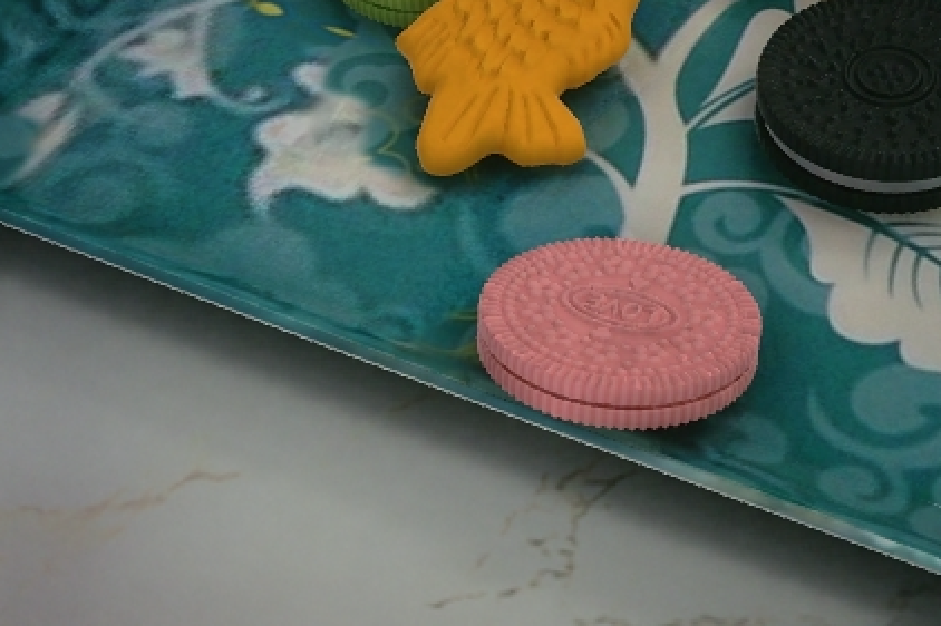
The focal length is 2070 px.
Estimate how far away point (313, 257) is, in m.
0.355
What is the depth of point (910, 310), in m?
0.341
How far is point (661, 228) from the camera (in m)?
0.356
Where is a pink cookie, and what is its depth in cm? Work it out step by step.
Location: (612, 308)
Endpoints: (477, 323), (757, 344)
Size in the image = √((757 − 477)² + (344 − 323)²) = 281 px
True size ≈ 4.3 cm
Distance = focal length × true size / size in the image = 2070 × 4.3 / 281 = 31.7 cm
